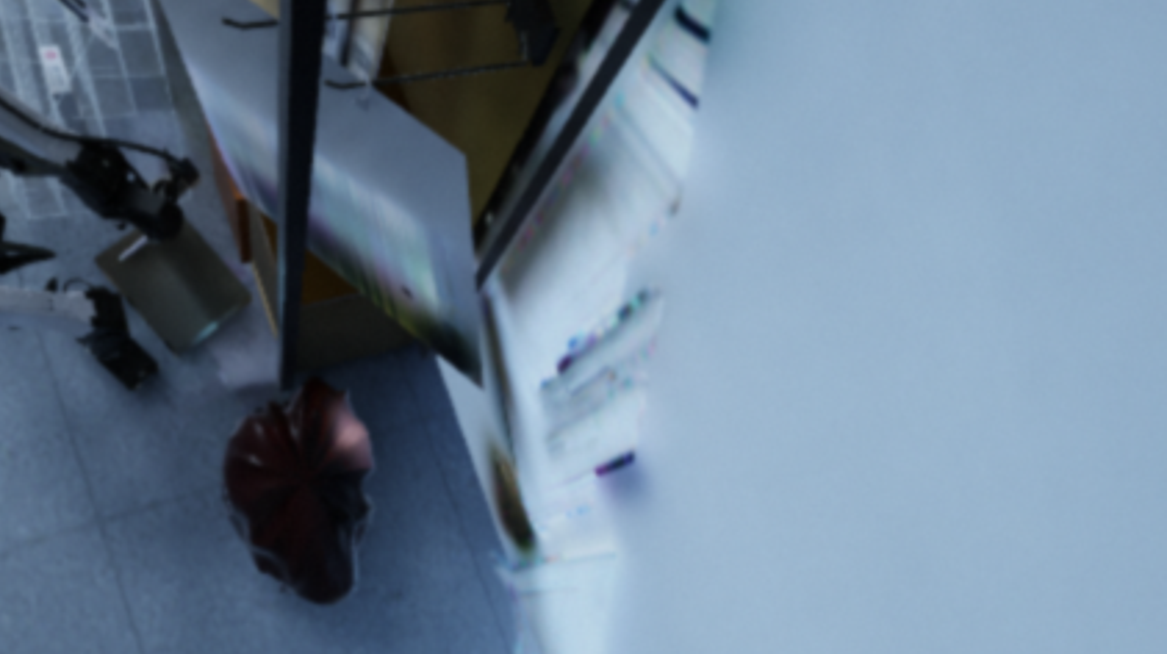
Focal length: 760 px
(1) What's the distance to the dark red sack from the camera position? Roughly is fine.
Solution: 1.2 m
(2) what length is the dark red sack
Roughly is fine.
Solution: 0.3 m
(3) How wide is the dark red sack? Roughly is fine.
Solution: 0.2 m
(4) Estimate how far from the lens the dark rectangular slab located at <187, 292> is. Roughly is fine.
Solution: 1.4 m
